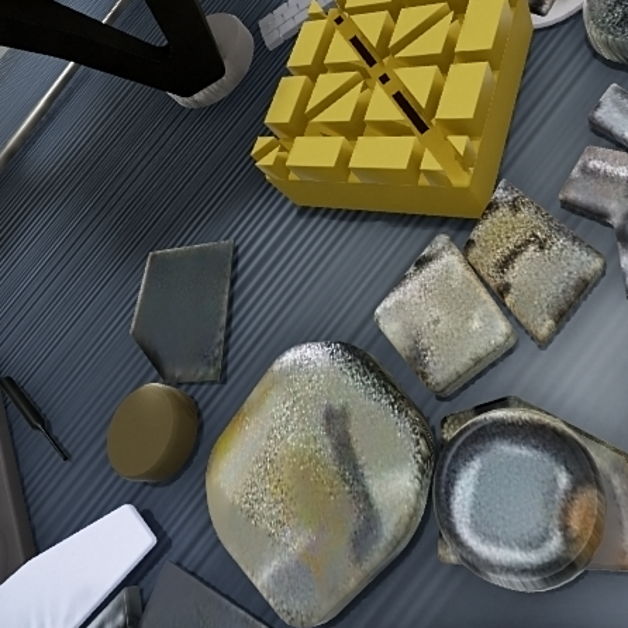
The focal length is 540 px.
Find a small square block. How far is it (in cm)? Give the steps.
Location: (420, 311)
Edge pixels: (407, 272), (482, 370)
Apparent size = √((482 − 407)² + (370 − 272)²) = 123 px
True size ≈ 2.4 cm
Depth = focal length × true size / apparent size = 540 × 2.4 / 123 = 10.5 cm
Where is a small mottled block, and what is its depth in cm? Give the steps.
Location: (510, 252)
Edge pixels: (476, 225), (577, 303)
Apparent size = √((577 − 476)² + (303 − 225)²) = 128 px
True size ≈ 2.5 cm
Depth = focal length × true size / apparent size = 540 × 2.5 / 128 = 10.5 cm
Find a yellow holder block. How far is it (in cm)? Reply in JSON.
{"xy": [441, 58], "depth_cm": 10.9}
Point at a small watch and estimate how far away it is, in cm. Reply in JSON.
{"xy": [554, 525], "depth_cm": 7.6}
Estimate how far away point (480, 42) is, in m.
0.104
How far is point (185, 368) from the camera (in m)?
0.129
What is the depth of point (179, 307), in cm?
13.7
